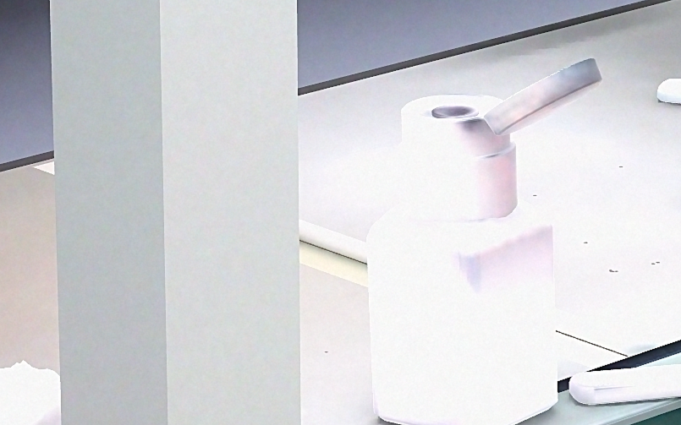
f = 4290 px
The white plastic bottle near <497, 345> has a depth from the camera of 162 cm.
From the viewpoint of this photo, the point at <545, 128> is 202 cm away.
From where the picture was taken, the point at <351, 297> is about 179 cm away.
